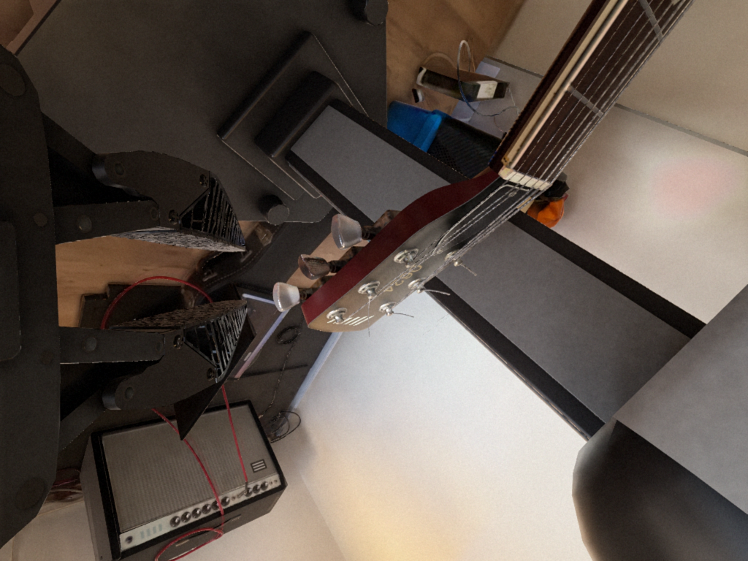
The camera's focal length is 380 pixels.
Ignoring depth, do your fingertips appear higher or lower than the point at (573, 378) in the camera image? higher
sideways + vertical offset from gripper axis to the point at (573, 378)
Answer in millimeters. right: 241 mm / down: 101 mm
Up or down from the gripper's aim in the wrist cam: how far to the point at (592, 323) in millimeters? down: 49 mm
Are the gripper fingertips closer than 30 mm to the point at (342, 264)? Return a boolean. false
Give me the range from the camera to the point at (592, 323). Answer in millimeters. approximately 366 mm
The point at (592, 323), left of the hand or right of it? right
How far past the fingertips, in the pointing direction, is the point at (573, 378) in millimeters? approximately 184 mm
